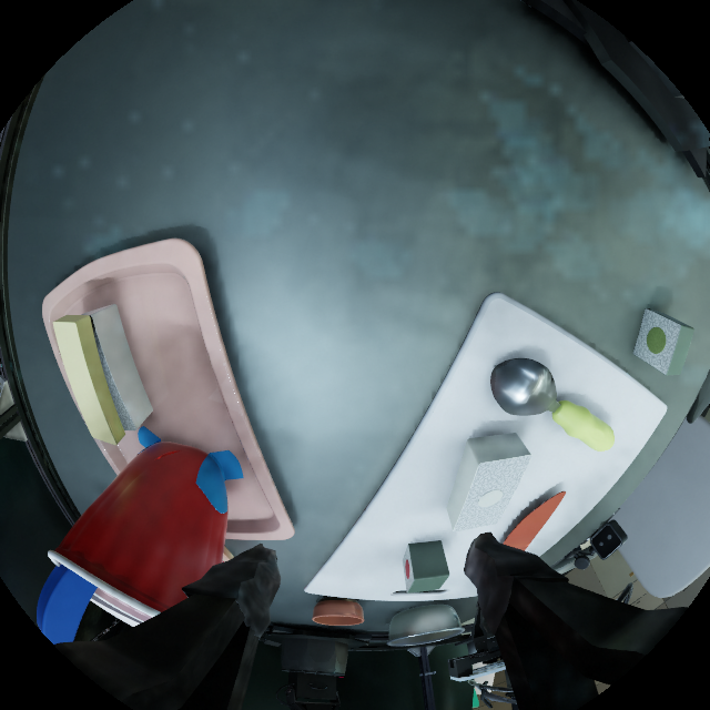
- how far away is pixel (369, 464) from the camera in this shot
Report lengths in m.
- approximately 0.170 m
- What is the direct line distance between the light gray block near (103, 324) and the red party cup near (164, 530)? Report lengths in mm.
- approximately 107 mm
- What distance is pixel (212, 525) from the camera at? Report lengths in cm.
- approximately 12.3 cm
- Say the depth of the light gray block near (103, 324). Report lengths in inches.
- approximately 4.3 in
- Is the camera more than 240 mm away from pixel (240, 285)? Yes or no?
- no
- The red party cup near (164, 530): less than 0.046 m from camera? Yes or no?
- no
